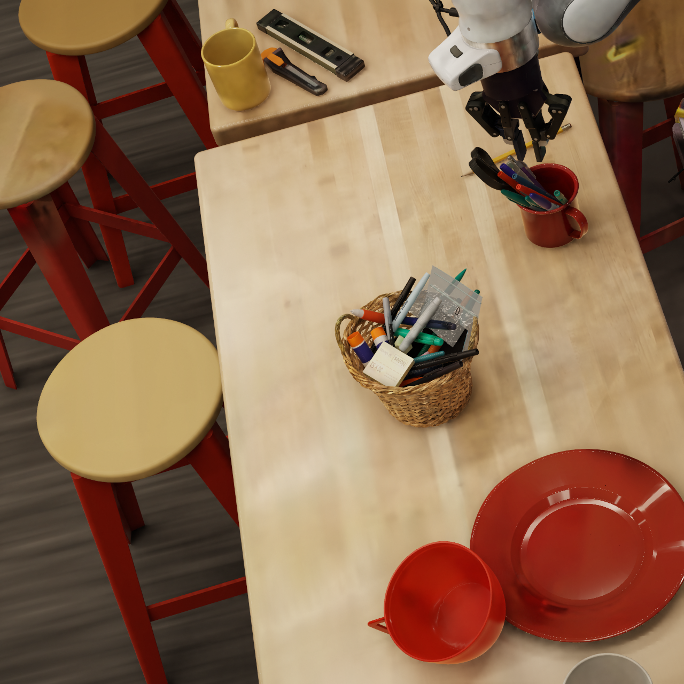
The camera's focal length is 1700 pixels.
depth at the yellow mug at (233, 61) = 8.7 ft
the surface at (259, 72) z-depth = 8.6 ft
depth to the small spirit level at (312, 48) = 8.8 ft
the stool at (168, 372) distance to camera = 9.1 ft
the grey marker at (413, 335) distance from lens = 7.0 ft
